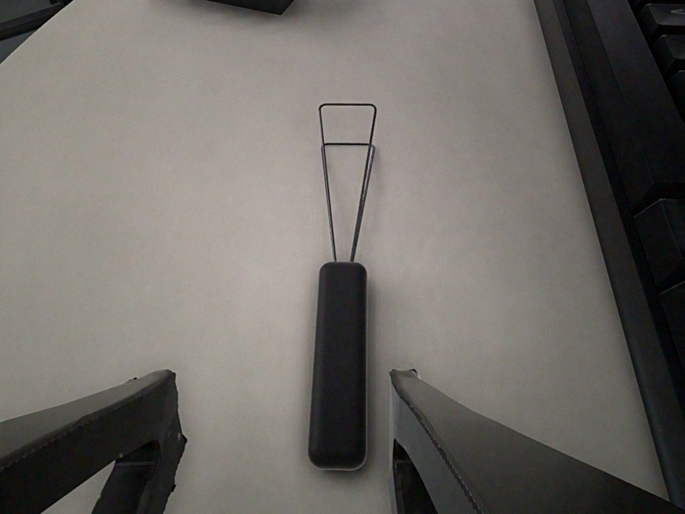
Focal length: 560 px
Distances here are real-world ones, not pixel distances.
Give me the direct distance from point (546, 340) to point (386, 329).
4.1 centimetres
From the camera's point of view, is point (273, 391) more than 7.7 centimetres away? Return a boolean.
True
Any idea how far point (611, 458) is from point (480, 326)?
4.2 centimetres
Estimate how far from the lens point (386, 329) is.
14.6 centimetres
Tell me the distance from the viewpoint to point (122, 343).
14.5 centimetres
If you stretched a string from point (89, 226) straight to point (122, 343), how long would it be?
4.5 centimetres
